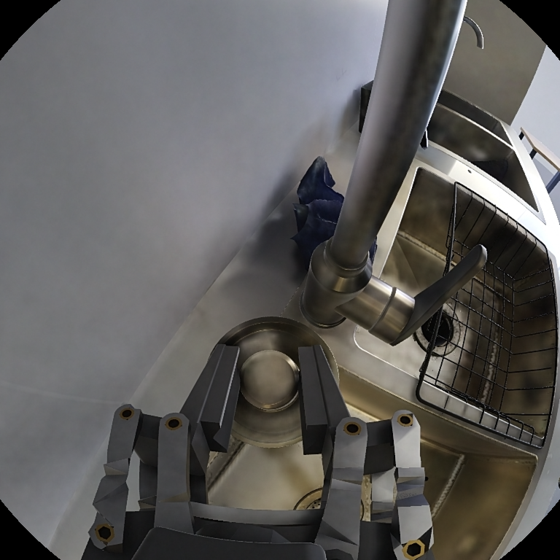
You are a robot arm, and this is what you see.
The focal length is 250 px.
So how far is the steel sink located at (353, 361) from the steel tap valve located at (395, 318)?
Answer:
6.8 centimeters
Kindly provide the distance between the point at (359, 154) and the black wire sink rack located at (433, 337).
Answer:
20.2 centimeters
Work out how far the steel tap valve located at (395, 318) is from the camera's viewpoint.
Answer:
15.5 centimeters
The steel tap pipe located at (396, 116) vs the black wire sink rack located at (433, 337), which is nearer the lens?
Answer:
the steel tap pipe
